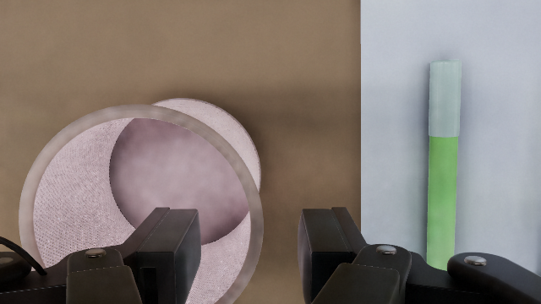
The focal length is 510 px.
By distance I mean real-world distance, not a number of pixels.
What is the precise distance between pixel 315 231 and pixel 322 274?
19 millimetres

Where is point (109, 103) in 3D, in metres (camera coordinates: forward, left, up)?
(0.274, 0.086, 0.026)

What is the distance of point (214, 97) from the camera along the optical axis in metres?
0.273

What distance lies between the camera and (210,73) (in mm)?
271

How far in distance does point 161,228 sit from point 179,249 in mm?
17

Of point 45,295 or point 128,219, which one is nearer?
point 45,295

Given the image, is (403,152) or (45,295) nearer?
(45,295)

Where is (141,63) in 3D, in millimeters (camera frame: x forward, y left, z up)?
(270, 68, 47)

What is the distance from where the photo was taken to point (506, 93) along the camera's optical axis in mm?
270

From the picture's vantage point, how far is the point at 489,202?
11.00 inches

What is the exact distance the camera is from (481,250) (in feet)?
0.931

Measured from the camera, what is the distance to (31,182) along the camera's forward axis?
0.180 m

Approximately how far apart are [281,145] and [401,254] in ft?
0.546

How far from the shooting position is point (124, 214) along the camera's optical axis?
0.281 m

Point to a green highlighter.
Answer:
(446, 188)

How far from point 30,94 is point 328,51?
0.161 meters

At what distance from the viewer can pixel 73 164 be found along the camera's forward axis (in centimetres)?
21.7
